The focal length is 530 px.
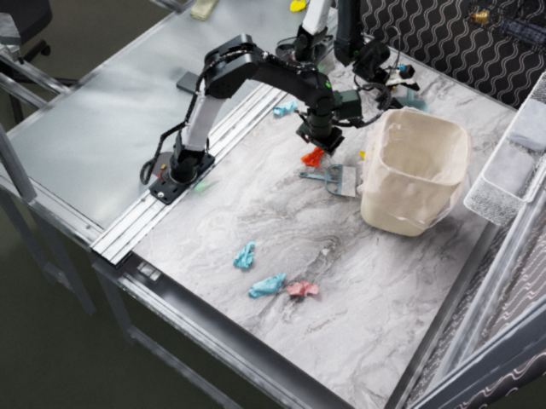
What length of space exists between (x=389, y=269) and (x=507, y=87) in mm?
821

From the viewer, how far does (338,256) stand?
1.35 metres

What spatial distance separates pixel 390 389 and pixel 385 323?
0.505 feet

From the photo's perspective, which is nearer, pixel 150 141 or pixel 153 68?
pixel 150 141

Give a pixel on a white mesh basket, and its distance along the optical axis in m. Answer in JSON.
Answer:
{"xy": [531, 178], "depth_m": 1.131}

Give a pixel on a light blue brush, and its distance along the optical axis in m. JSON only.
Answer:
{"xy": [343, 184], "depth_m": 1.473}

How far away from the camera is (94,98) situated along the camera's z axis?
1583 mm

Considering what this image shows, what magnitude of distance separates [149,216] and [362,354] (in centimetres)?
63.1

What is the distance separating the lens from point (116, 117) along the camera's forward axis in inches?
60.98

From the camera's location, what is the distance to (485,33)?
1650 millimetres

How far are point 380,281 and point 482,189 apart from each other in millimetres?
387

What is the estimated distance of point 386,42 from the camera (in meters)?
1.89

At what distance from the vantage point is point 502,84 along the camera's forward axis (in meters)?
1.74

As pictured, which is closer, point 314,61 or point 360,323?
point 360,323

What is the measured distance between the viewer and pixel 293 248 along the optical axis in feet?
4.44

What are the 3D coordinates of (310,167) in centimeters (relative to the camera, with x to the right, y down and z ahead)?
(10.8, -10.5, 150.5)

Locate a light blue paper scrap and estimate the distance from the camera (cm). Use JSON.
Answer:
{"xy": [293, 103], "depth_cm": 162.6}

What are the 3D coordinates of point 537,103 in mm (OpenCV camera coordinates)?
(616, -235, 1235)

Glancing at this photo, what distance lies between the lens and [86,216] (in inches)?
53.46

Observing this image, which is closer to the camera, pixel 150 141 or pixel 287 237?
pixel 287 237
